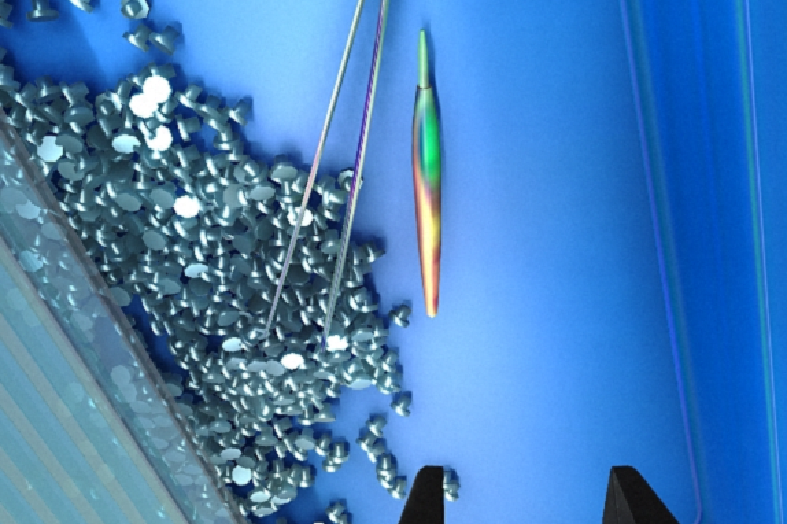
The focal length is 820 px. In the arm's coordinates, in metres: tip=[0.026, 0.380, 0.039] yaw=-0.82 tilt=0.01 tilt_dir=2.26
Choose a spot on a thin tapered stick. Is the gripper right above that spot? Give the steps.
Thin tapered stick: at (421, 152)
Where the gripper would land: (492, 178)
Gap right in the image: about -0.017 m
Gap up in the image: about 0.010 m
Image right, in the arm's axes = (cos(yaw), sin(yaw)) = (cos(-0.82), sin(-0.82)) = (0.682, -0.731)
Image up, in the arm's axes = (-sin(yaw), cos(yaw)) = (0.731, 0.682)
Move = gap right * image right + gap up * image up = -0.017 * (0.682, -0.731) + 0.010 * (0.731, 0.682) = (-0.004, 0.019) m
Target = tip + move = (0.026, 0.380) + (-0.004, 0.019) = (0.022, 0.399) m
Distance to move = sqrt((-0.004)^2 + 0.019^2) = 0.019 m
Lined up (within 0.02 m)? 0.019 < 0.02, so yes
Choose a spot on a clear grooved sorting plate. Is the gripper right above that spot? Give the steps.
Clear grooved sorting plate: at (104, 331)
Where the gripper would land: (492, 178)
Gap right in the image: about -0.084 m
Gap up in the image: about -0.018 m
Image right, in the arm's axes = (cos(yaw), sin(yaw)) = (cos(-0.82), sin(-0.82)) = (0.682, -0.731)
Image up, in the arm's axes = (-sin(yaw), cos(yaw)) = (0.731, 0.682)
Move = gap right * image right + gap up * image up = -0.084 * (0.682, -0.731) + (-0.018) * (0.731, 0.682) = (-0.070, 0.049) m
Target = tip + move = (0.026, 0.380) + (-0.070, 0.049) = (-0.044, 0.429) m
Distance to move = sqrt((-0.070)^2 + 0.049^2) = 0.085 m
Lined up (within 0.02 m)? 0.085 >= 0.02, so no
